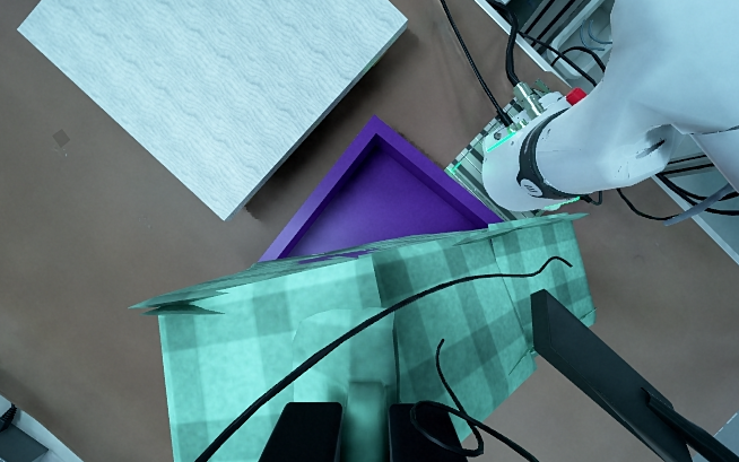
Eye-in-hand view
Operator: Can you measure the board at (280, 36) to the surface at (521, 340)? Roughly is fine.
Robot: 53 cm
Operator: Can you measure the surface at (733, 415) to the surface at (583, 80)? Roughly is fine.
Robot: 131 cm
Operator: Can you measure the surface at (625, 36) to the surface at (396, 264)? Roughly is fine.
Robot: 25 cm
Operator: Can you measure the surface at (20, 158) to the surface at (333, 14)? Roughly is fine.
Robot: 66 cm
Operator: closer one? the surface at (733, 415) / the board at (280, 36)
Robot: It's the board at (280, 36).
